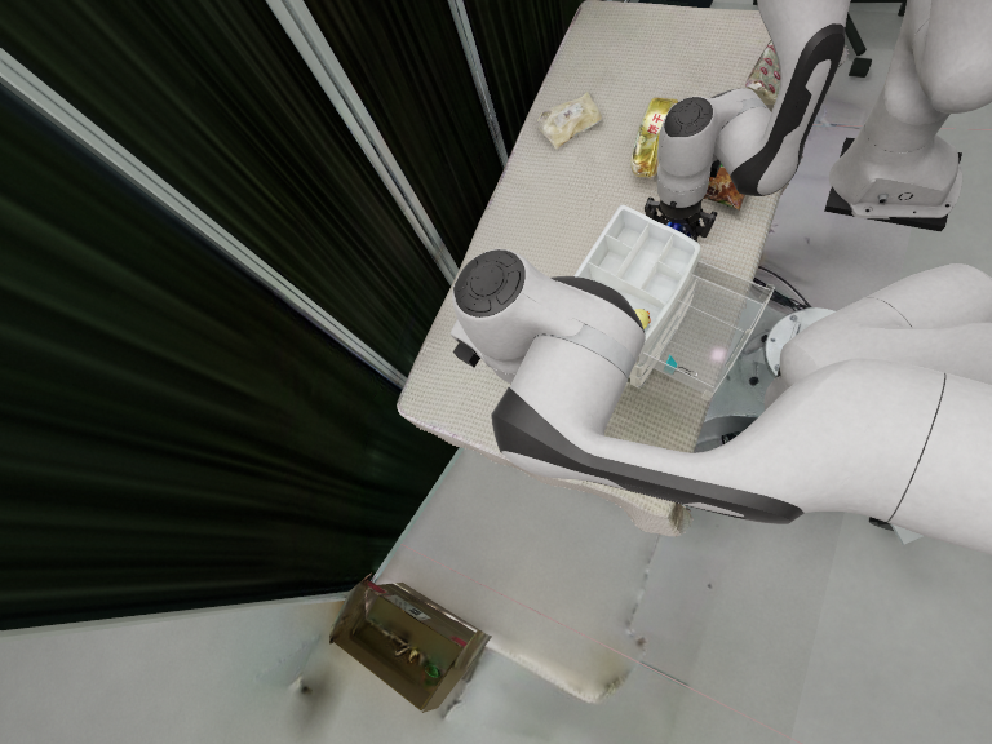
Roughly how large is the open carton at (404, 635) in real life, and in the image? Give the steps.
Real span ≈ 38.7 cm
Endpoints: (348, 594), (461, 677)
Span in pixels = sqrt((461 - 348)^2 + (677 - 594)^2) = 140 px
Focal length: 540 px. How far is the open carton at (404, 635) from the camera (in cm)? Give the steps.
Distance = focal length * real span / span in pixels = 540 * 38.7 / 140 = 149.3 cm
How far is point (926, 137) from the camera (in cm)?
91.4
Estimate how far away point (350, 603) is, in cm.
153.3
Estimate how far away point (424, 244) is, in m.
1.672
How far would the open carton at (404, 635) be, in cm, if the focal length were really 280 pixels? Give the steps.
Distance = focal length * real span / span in pixels = 280 * 38.7 / 140 = 77.4 cm
